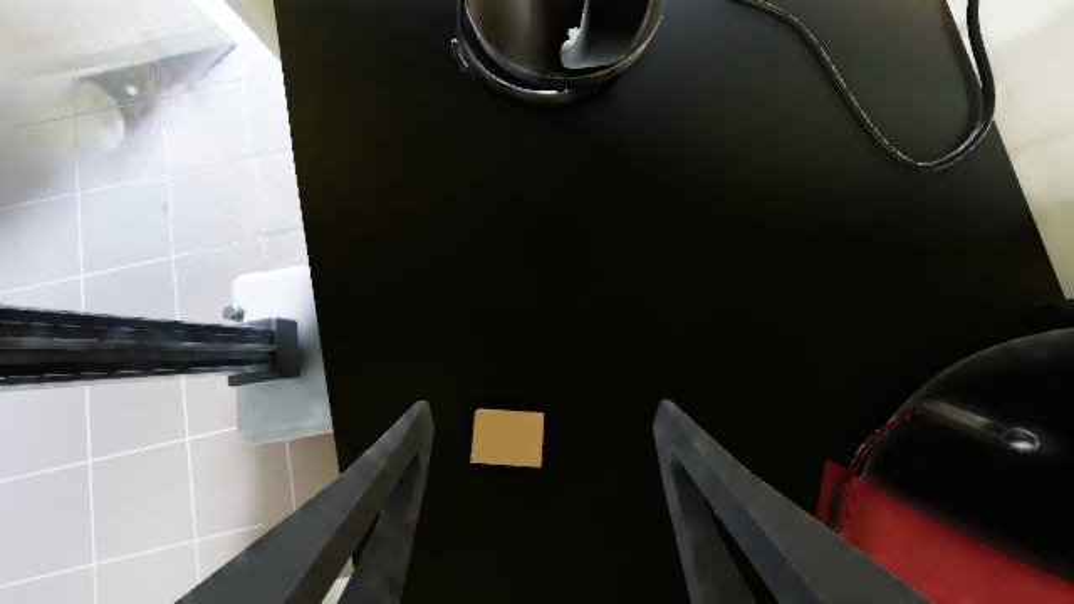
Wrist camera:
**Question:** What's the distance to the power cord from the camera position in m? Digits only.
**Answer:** 0.278

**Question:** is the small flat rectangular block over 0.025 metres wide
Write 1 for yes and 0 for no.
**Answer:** 1

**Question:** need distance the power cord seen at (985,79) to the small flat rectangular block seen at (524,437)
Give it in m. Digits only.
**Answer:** 0.452

